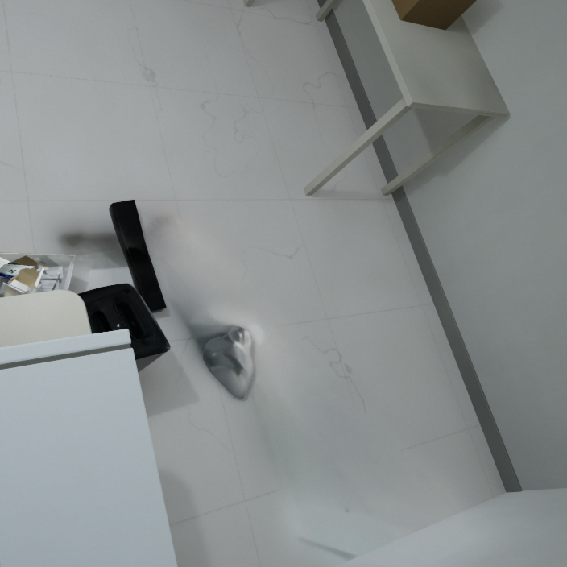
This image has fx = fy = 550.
Q1. How far would I have to move to get from the spot at pixel [155, 469] to the grey bag at [225, 354] in a straight line?
A1. 53.8 in.

Q2. Which of the spot at pixel [87, 537] or the grey bag at [225, 354] is the shorter distance from the camera?
A2. The spot at pixel [87, 537].

Q3. Please tell me whether the spot at pixel [244, 375] or the spot at pixel [60, 416] is farther from the camera.
A3. The spot at pixel [244, 375].

Q4. I need to know: is the spot at pixel [110, 473] nearer the camera than the spot at pixel [88, 308] is? True or false?
A4. True.

Q5. The spot at pixel [56, 364]: less than 70 in from camera? True or false?
A5. True.

Q6. In this picture, how far from the camera is the spot at pixel [155, 469]?
A6. 28.9 in.

